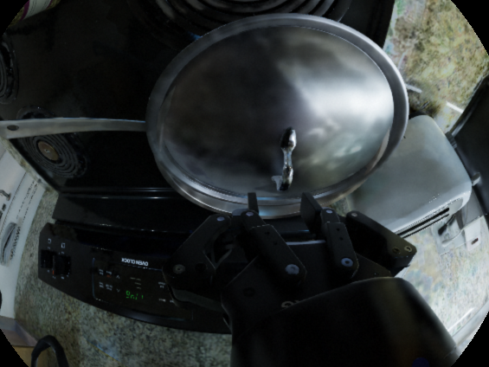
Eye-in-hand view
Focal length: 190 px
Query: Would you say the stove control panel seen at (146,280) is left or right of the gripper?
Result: left
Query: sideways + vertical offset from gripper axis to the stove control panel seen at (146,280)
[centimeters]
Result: left 21.1 cm, down 20.2 cm
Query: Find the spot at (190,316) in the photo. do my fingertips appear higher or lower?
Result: higher
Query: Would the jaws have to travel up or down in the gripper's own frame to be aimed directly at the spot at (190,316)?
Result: down
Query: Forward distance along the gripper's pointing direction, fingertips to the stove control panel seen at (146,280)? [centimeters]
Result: around 6.2 cm
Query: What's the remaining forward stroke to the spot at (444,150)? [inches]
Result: around 2.0 in
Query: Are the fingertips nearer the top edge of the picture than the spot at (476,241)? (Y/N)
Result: Y
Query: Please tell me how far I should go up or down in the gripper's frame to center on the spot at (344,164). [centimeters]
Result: up 1.9 cm
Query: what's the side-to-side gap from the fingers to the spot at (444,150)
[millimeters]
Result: right 318 mm
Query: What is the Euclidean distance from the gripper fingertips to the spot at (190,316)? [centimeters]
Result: around 27.6 cm
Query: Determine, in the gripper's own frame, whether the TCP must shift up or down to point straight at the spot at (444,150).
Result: up
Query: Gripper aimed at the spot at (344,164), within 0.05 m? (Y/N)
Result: N
